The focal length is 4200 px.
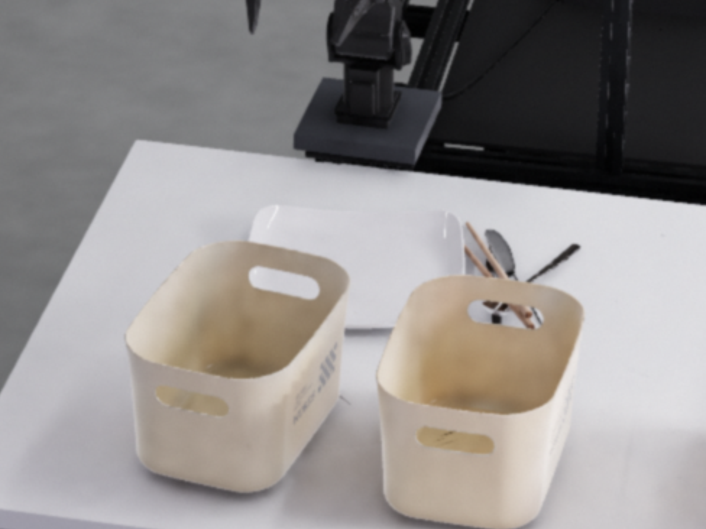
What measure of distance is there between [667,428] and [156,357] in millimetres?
524

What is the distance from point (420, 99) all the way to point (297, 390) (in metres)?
0.737

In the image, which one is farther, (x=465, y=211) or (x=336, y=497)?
(x=465, y=211)

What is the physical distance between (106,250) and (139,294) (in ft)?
0.322

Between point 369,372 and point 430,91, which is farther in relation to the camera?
point 430,91

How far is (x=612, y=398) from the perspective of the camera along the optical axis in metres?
4.314

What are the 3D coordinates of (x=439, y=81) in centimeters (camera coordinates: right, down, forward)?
(10.1, -21.5, 492.8)

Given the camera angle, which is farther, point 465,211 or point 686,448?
point 465,211

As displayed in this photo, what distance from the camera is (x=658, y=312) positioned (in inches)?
175.56

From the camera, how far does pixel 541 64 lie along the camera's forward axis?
16.329 feet

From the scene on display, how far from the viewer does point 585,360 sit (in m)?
4.376

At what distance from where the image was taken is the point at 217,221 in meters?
4.612

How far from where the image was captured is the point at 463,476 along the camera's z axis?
13.342ft

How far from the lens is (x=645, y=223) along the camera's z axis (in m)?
4.621

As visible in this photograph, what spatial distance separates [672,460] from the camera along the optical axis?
4217 millimetres

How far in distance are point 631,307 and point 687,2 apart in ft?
2.348

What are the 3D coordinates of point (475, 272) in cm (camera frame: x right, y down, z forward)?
(13.2, 0.9, 452.6)
